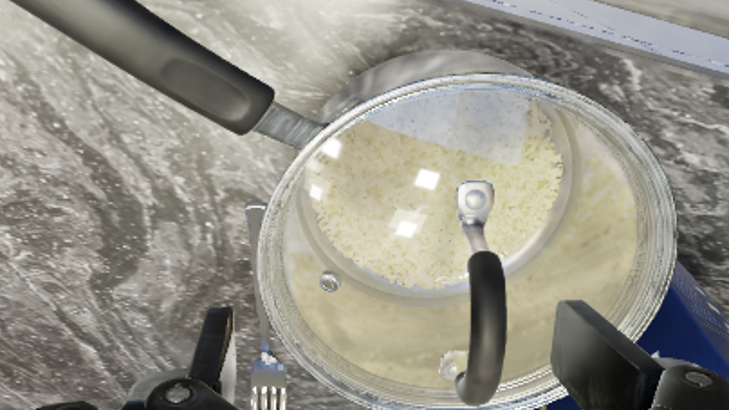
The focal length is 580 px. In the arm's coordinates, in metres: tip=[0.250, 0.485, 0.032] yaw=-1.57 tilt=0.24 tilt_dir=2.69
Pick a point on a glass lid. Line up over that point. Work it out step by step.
Glass lid: at (461, 270)
Spot straight below the gripper: (376, 204)
Offset right in the picture ≈ 0.035 m
Offset up in the picture ≈ -0.025 m
Picture right, in the arm's axes = (cos(yaw), sin(yaw)) = (cos(-1.57), sin(-1.57)) = (0.001, -1.000)
Picture up, in the arm's axes = (-sin(yaw), cos(yaw)) = (1.000, 0.001)
Move = offset right * picture right + offset up * picture up = 0.035 * (0.001, -1.000) + (-0.025) * (1.000, 0.001) = (-0.025, -0.035) m
Target = tip + move = (0.250, 0.485) + (-0.025, -0.035) = (0.225, 0.450) m
Length of the move = sqrt((-0.025)^2 + (-0.035)^2) = 0.043 m
Already lined up (within 0.02 m)? 0.043 >= 0.02, so no
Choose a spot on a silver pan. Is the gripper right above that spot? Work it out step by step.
Silver pan: at (96, 0)
Spot straight below the gripper: (376, 204)
Offset right in the picture ≈ -0.095 m
Offset up in the picture ≈ 0.077 m
Picture right, in the arm's axes = (cos(yaw), sin(yaw)) = (cos(-1.57), sin(-1.57)) = (0.001, -1.000)
Picture up, in the arm's axes = (-sin(yaw), cos(yaw)) = (1.000, 0.001)
Move = offset right * picture right + offset up * picture up = -0.095 * (0.001, -1.000) + 0.077 * (1.000, 0.001) = (0.077, 0.095) m
Target = tip + move = (0.250, 0.485) + (0.077, 0.095) = (0.327, 0.580) m
Length of the move = sqrt(0.077^2 + 0.095^2) = 0.122 m
Lined up (within 0.02 m)? 0.122 >= 0.02, so no
